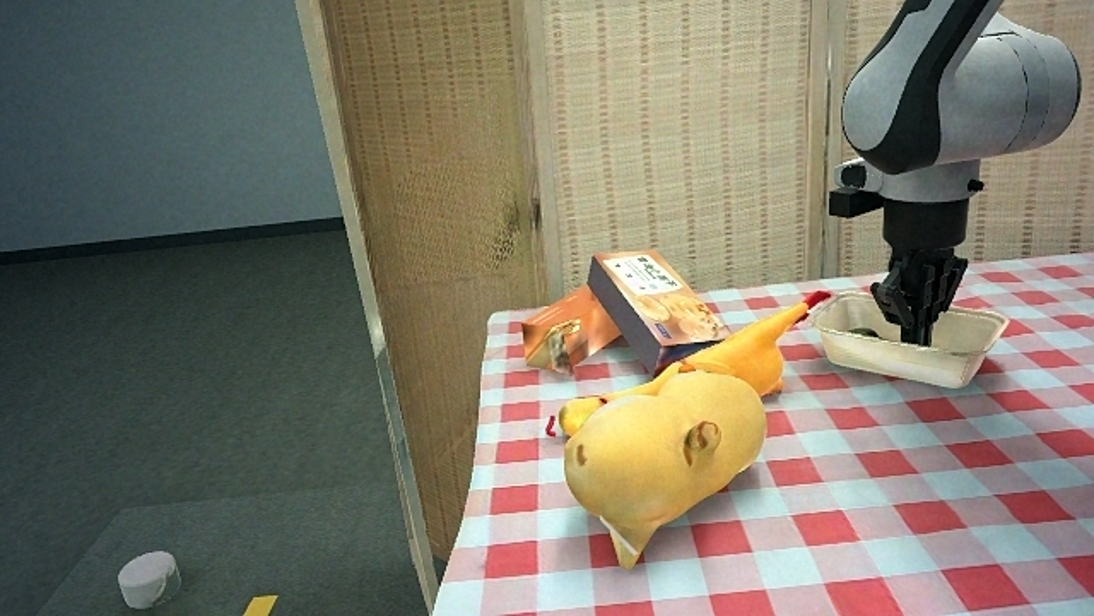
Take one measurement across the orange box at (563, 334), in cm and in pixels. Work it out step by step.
True size ≈ 7.8 cm
Endpoints: (545, 308), (582, 361)
Apparent size = √((582 − 545)² + (361 − 308)²) = 65 px
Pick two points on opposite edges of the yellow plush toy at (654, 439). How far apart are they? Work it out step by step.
True size ≈ 10.1 cm
Endpoints: (618, 398), (704, 497)
Apparent size = √((704 − 618)² + (497 − 398)²) = 131 px
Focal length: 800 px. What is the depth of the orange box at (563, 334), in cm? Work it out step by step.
Depth = focal length × true size / apparent size = 800 × 7.8 / 65 = 96.0 cm
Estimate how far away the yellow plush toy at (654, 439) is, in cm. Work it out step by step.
Depth = focal length × true size / apparent size = 800 × 10.1 / 131 = 61.7 cm
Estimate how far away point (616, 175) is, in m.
1.208
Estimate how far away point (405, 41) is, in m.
1.294
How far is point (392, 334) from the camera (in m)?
1.603
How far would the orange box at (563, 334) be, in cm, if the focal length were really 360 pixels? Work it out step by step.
Depth = focal length × true size / apparent size = 360 × 7.8 / 65 = 43.2 cm
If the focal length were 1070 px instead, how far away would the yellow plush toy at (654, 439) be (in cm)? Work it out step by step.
Depth = focal length × true size / apparent size = 1070 × 10.1 / 131 = 82.5 cm
